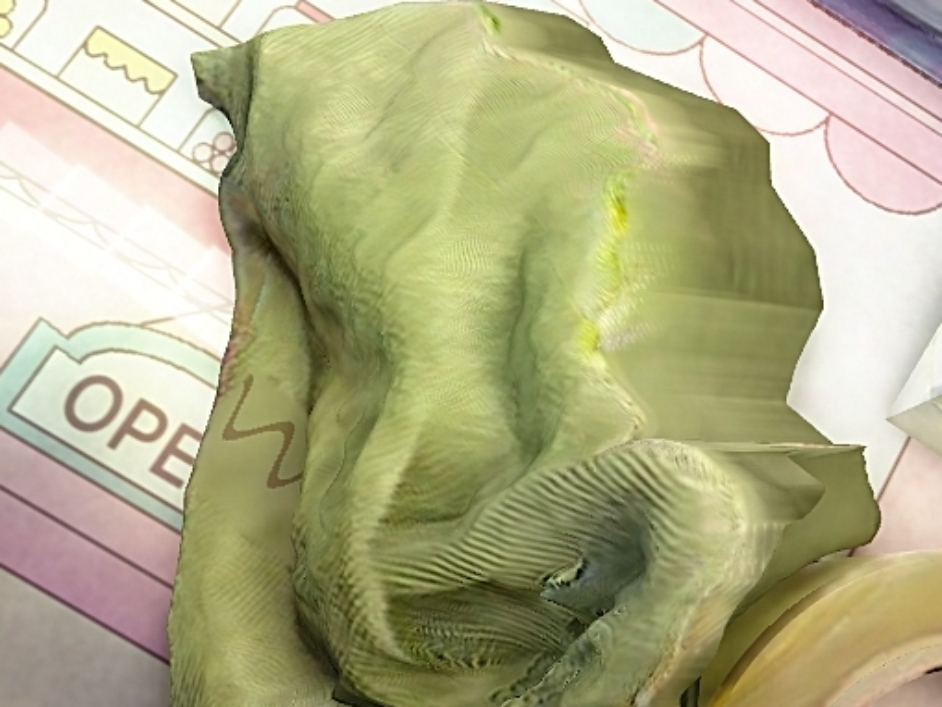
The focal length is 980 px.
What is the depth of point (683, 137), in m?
0.209
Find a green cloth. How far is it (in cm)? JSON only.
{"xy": [393, 572], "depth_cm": 16.4}
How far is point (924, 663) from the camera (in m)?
0.176
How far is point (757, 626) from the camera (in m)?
0.180
